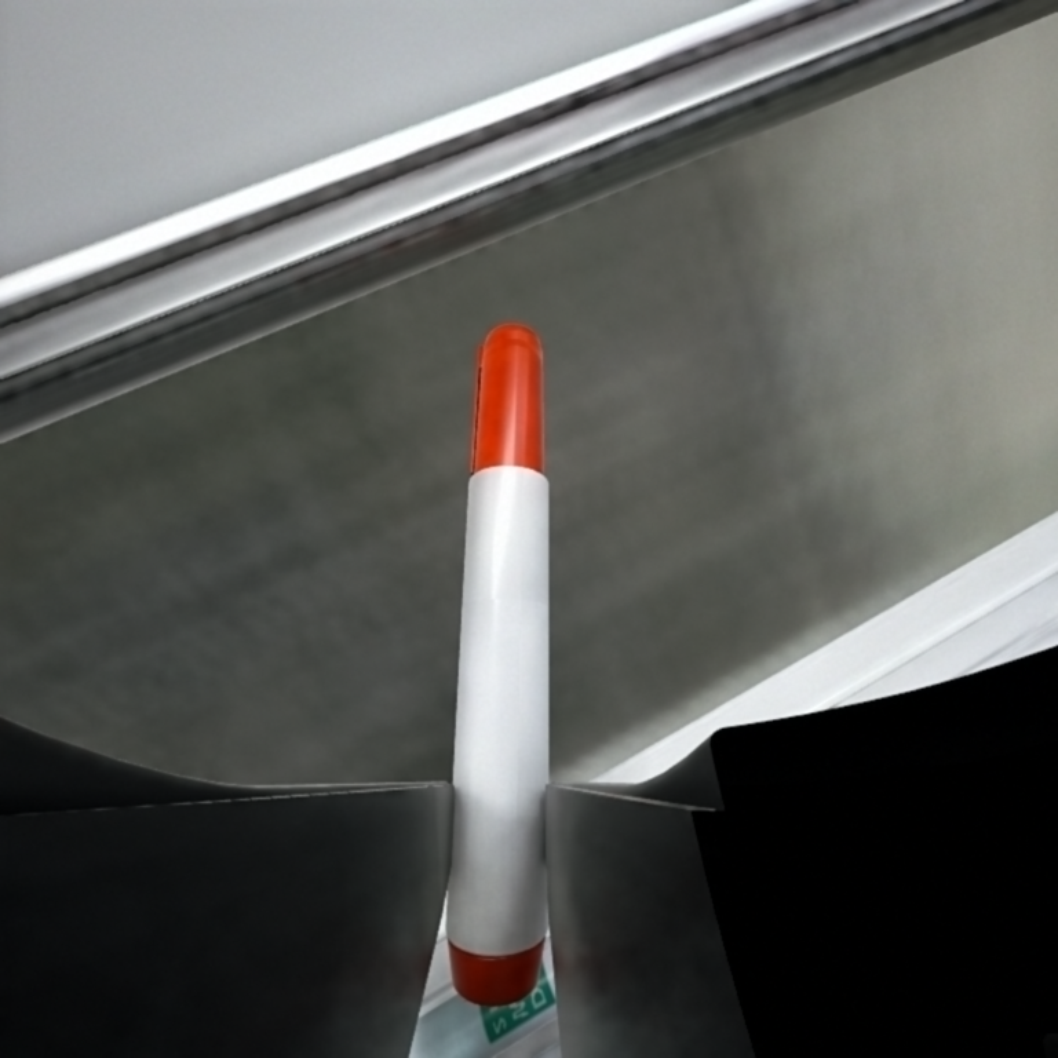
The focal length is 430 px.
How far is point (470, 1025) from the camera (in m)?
0.13
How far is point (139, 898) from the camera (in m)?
0.02
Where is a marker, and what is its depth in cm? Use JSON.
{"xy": [513, 857], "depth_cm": 7.1}
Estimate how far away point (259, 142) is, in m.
0.09
